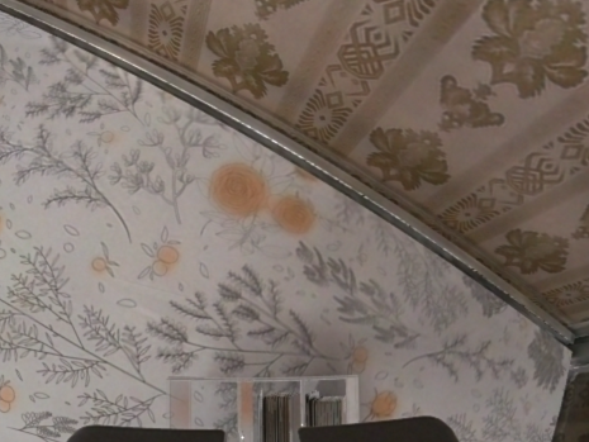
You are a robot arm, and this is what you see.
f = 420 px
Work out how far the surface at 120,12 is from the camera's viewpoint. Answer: About 295 mm
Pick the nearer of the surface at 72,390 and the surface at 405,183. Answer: The surface at 72,390
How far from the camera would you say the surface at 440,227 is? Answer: About 358 mm
